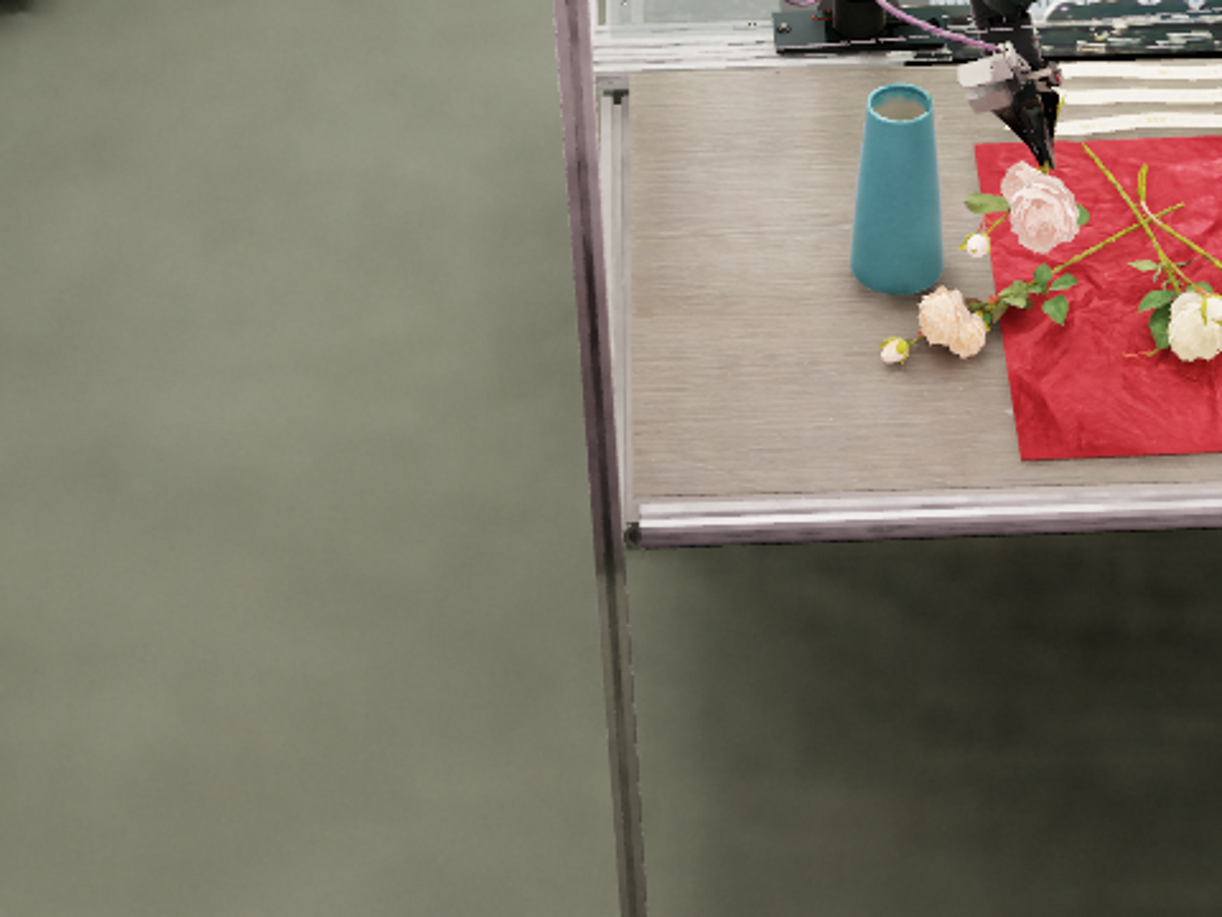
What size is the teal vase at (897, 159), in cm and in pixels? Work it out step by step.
Actual size ~ 23.0 cm
Edge pixels: (897, 84), (897, 294)
Size in the image = 294 - 84 = 210 px
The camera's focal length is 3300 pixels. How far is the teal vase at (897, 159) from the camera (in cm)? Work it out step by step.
Distance from the camera = focal length * actual size / size in the image = 3300 * 23.0 / 210 = 361.4 cm
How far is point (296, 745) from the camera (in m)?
4.088
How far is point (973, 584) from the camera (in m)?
4.287
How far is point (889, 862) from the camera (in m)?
3.949
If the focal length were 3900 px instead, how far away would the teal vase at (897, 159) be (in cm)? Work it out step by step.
Distance from the camera = focal length * actual size / size in the image = 3900 * 23.0 / 210 = 427.1 cm
